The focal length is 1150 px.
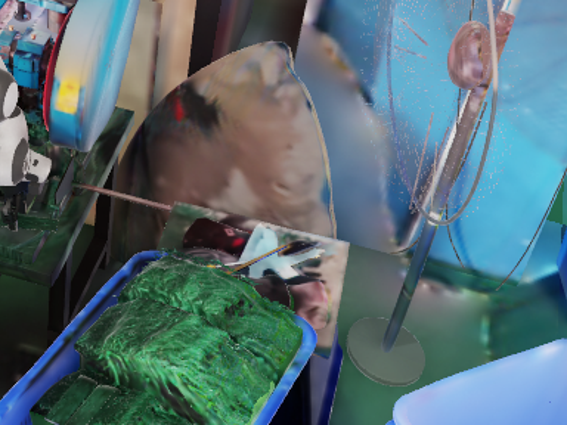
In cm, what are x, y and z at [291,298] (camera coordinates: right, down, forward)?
(2.1, 22.2, 296.3)

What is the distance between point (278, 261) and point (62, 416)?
2.877 ft

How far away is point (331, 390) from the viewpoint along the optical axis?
3392mm

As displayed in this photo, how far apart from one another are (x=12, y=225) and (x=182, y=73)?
118.0cm

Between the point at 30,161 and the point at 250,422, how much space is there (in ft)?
2.453

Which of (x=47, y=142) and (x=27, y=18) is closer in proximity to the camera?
(x=27, y=18)

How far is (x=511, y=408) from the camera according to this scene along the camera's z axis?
2.291 m

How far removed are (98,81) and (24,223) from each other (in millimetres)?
472

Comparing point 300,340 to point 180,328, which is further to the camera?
point 300,340

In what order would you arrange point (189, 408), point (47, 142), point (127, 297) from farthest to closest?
point (47, 142) > point (127, 297) > point (189, 408)

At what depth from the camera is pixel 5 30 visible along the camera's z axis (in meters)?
2.572

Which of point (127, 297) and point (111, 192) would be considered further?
point (111, 192)

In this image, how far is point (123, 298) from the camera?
2.586 meters

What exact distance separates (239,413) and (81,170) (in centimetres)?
83.4

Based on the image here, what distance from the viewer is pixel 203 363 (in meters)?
2.394

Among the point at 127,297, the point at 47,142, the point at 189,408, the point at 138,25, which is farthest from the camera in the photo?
the point at 138,25

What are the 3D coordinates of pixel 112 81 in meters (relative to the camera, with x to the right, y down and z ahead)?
(-0.398, -0.305, 2.672)

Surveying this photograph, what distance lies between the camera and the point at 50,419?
2356 mm

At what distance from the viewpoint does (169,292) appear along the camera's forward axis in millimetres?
2516

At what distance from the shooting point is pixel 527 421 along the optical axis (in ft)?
7.703

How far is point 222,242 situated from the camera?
3056mm

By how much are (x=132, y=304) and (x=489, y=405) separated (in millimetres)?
802

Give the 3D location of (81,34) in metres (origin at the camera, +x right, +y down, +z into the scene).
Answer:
(-0.423, -0.374, 2.404)
